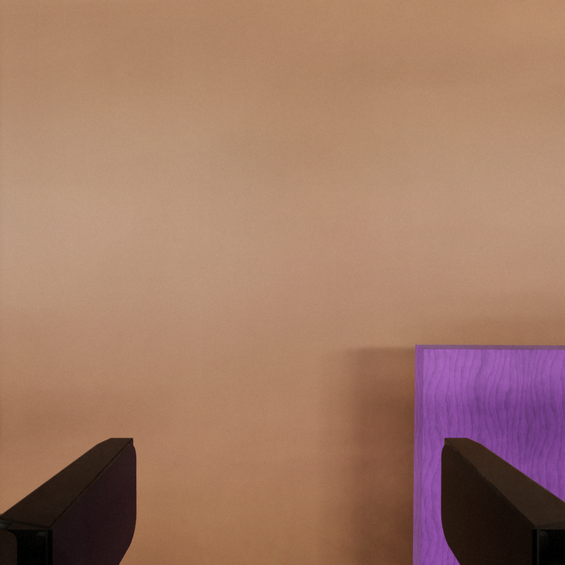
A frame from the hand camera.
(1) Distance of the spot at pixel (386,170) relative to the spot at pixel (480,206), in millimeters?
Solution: 87 millimeters.
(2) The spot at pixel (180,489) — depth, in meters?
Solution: 0.392 meters.
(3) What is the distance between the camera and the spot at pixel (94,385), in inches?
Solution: 15.4 inches.
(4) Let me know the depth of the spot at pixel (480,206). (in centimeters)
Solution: 38.7 centimeters.
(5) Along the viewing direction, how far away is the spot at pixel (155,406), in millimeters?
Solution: 390 millimeters.
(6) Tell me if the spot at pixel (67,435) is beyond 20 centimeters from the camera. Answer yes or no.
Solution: Yes.
